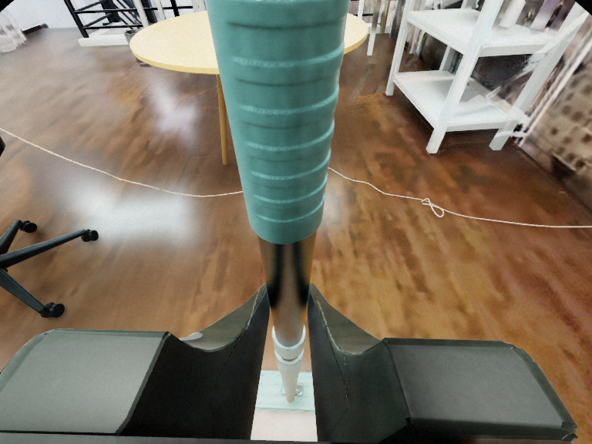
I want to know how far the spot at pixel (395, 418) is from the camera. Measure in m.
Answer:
0.031 m
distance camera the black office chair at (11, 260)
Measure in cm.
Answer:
108.5 cm
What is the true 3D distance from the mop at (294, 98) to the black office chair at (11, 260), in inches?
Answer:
63.3 in
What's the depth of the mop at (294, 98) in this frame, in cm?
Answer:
4.5 cm
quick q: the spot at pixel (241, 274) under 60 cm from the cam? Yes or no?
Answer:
no
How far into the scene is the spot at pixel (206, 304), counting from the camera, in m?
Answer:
1.064 m
